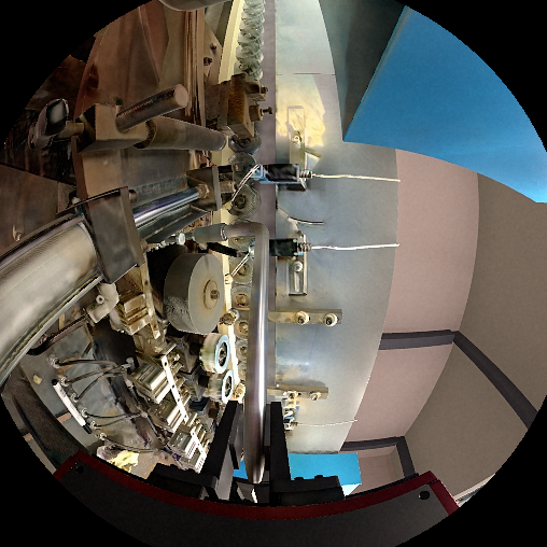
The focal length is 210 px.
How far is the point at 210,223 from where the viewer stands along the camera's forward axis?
335 mm

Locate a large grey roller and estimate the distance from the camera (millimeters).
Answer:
[191, 275], 247 millimeters

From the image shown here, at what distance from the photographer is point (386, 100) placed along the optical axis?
0.076m

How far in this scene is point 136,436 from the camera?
33.2 cm

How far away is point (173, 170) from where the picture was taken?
21.5 cm

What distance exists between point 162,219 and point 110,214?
12.5cm

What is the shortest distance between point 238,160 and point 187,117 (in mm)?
129

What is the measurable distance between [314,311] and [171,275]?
0.253 metres

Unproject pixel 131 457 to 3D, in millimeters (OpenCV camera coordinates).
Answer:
(-312, 405, 244)

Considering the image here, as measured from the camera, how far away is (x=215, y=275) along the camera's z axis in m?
0.321

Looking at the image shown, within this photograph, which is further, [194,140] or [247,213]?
[247,213]

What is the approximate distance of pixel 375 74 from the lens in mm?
57

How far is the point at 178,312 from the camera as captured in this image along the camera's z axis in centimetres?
24.6

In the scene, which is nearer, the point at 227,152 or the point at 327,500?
the point at 327,500

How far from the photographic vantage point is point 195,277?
0.256 m

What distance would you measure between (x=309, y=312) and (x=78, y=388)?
18.99 inches

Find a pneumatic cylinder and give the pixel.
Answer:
[95, 252]

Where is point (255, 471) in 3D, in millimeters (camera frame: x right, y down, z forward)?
(-10, 115, 81)

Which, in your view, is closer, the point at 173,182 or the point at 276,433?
the point at 276,433

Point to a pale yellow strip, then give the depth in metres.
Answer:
(226, 62), 0.250 metres
